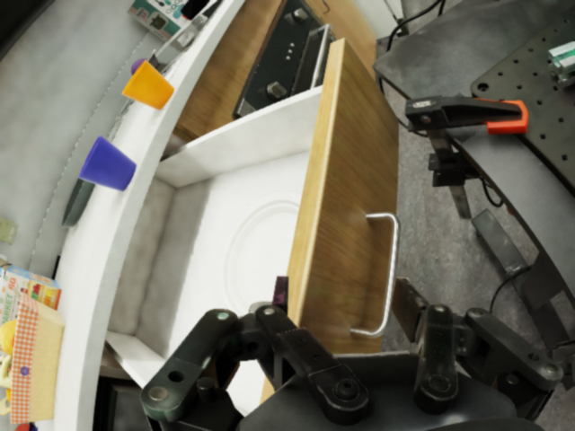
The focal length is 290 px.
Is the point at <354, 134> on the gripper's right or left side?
right
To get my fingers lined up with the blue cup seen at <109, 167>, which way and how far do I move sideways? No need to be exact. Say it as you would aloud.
thirty-one centimetres to the left
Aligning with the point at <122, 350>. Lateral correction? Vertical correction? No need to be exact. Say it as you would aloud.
thirty-two centimetres to the left and twenty-four centimetres down
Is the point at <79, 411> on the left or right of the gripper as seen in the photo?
left
